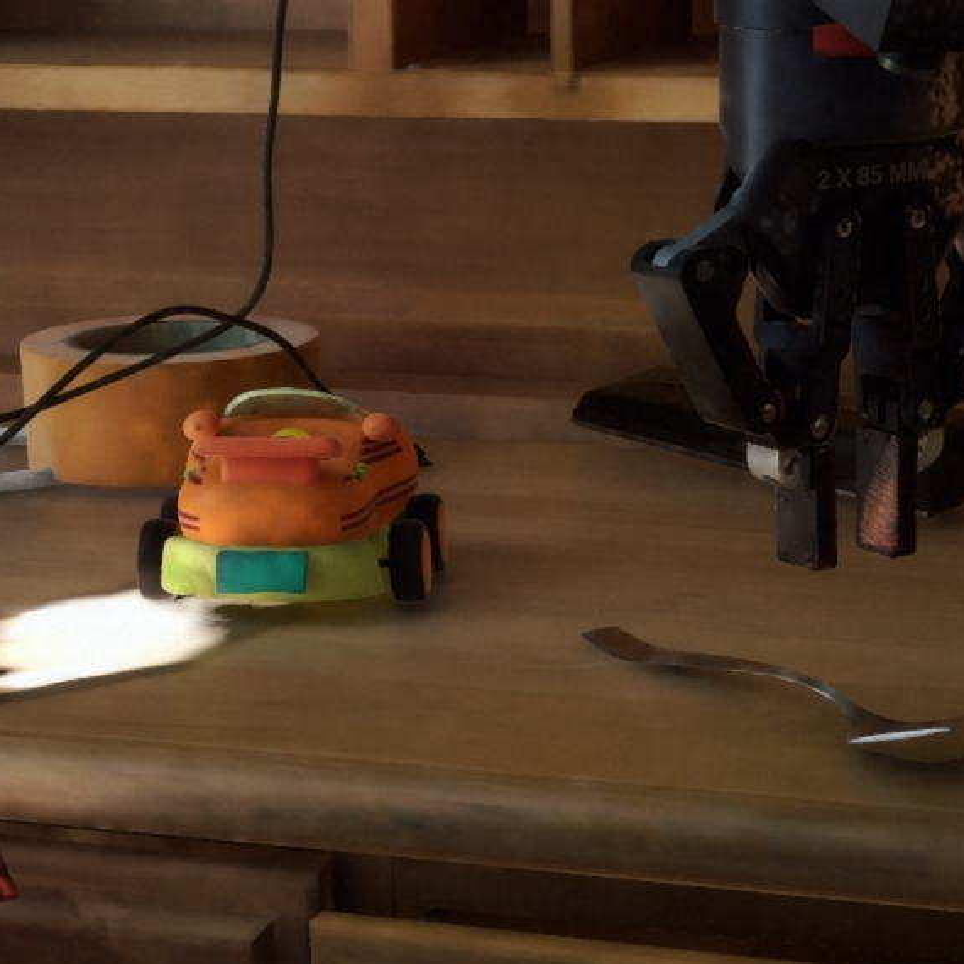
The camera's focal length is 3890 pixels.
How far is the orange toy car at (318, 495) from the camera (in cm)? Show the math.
Physical span ≈ 9.5 cm
Edge pixels: (167, 494), (439, 496)
Span in pixels = √((439 − 167)² + (496 − 494)²) = 272 px
Distance = focal length × physical span ÷ span in pixels = 3890 × 9.5 ÷ 272 = 135.9 cm
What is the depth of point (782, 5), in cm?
108.2
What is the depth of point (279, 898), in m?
1.130
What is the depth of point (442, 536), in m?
1.333
